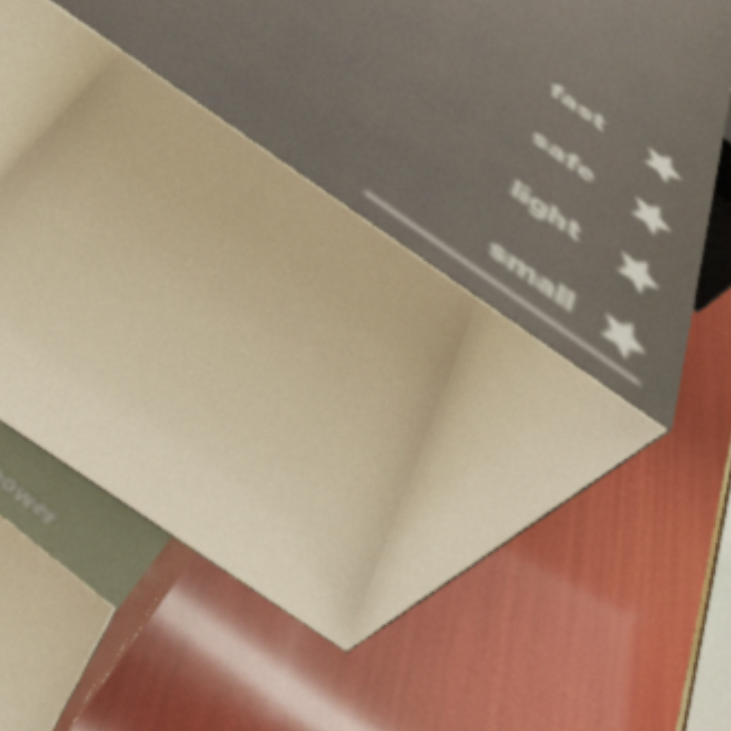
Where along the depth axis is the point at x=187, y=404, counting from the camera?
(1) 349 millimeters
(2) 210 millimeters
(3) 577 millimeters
(2) 210 millimeters
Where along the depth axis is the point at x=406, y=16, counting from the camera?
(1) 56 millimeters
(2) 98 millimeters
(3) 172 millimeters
(3) 172 millimeters
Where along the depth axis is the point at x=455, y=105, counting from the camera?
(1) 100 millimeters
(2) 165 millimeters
(2) 165 millimeters
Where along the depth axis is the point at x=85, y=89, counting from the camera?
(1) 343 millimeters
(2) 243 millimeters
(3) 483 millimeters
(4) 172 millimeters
(2) 243 millimeters
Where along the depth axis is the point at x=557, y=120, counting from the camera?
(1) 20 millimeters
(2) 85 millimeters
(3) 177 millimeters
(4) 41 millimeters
(3) 177 millimeters
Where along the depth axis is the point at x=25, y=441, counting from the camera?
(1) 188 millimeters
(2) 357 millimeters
(1) 188 millimeters
